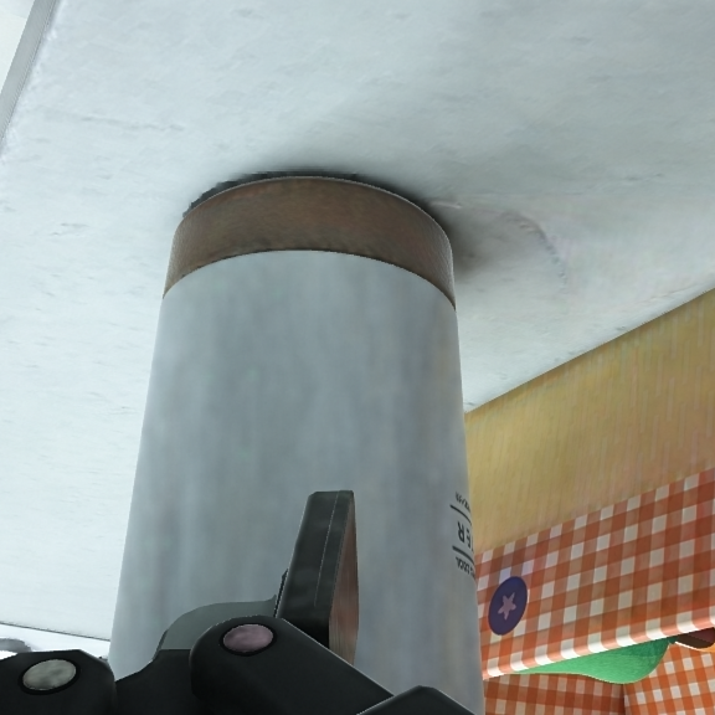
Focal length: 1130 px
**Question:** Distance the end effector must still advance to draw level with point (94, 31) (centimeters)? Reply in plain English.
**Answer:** Approximately 7.5 centimeters.

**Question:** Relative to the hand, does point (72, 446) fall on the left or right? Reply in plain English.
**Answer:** Looks like left.

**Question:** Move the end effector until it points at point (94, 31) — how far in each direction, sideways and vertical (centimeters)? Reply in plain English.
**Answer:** Adjust 9.9 centimeters left and 6.7 centimeters up.

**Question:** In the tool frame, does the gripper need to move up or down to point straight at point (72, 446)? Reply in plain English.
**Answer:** It's down.

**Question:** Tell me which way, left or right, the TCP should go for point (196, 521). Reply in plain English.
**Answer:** Left.

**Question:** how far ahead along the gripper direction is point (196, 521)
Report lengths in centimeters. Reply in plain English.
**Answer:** 5.3 centimeters.

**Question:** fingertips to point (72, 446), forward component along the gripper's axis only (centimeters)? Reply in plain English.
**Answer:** Still 25.3 centimeters.

